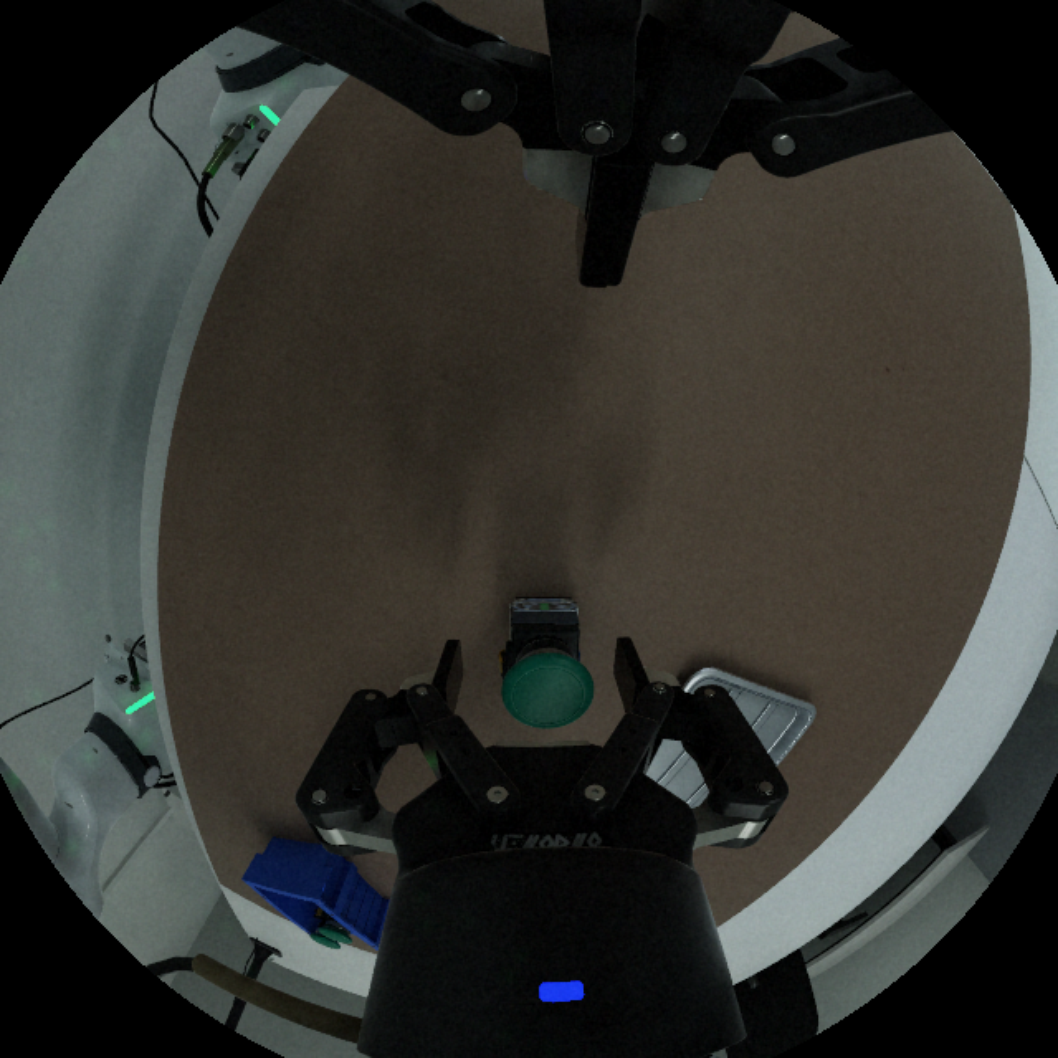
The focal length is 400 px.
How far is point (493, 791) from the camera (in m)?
0.089
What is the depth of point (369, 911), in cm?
28.4
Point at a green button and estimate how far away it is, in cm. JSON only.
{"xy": [549, 668], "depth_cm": 15.6}
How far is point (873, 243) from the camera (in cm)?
17.6
